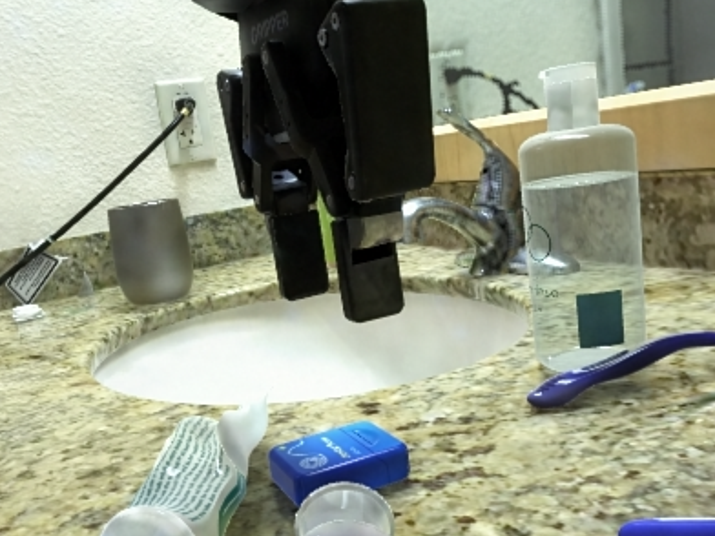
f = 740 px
Question: Judging by depth only, is point <422, 307> nearer to the viewer than the white toothpaste tube at <194, 502>?
Answer: nope

Question: what is distance between the clear bottle at <595, 285> and the faucet at <498, 195>
Answer: 0.323 m

Question: Work out whether point <119, 154> or the faucet at <498, 195> is the more distant one.
Answer: point <119, 154>

Question: Need depth of the clear bottle at <595, 285> from the camera.
Answer: 0.382 m

Question: What margin of depth does point <234, 385> have over point <378, 66>?
Answer: 0.572 m

Question: Estimate the real-world distance between the white toothpaste tube at <194, 502> and the cup at <159, 267>.
Answer: 0.559 m

Question: Find the distance between the cup at <159, 267> and the camera.
Answer: 0.772 m

